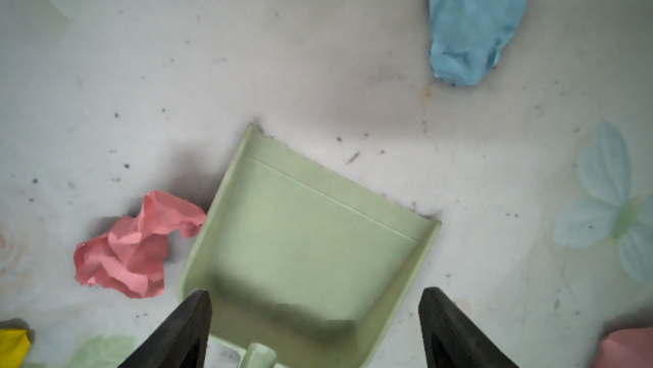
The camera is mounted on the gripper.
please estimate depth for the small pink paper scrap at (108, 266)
6.3 inches

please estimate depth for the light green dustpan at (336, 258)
7.3 inches

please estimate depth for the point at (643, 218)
7.8 inches

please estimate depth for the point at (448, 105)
7.0 inches

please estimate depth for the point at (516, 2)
6.2 inches

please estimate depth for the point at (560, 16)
6.9 inches

